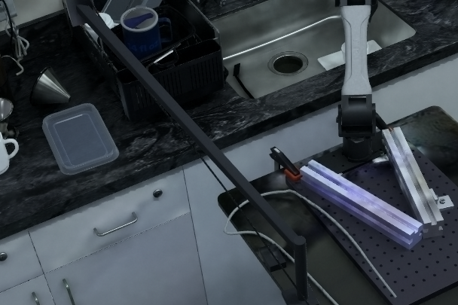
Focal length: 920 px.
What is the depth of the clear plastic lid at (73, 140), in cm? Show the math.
Actual size ≈ 14.4 cm
Edge pixels: (52, 150), (106, 127)
Size in the image = √((106 − 52)² + (150 − 127)²) = 59 px
Depth = focal length × actual size ÷ size in the image = 920 × 14.4 ÷ 59 = 224.5 cm
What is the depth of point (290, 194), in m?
2.061
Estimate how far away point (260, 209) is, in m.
1.717
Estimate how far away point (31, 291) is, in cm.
225.8
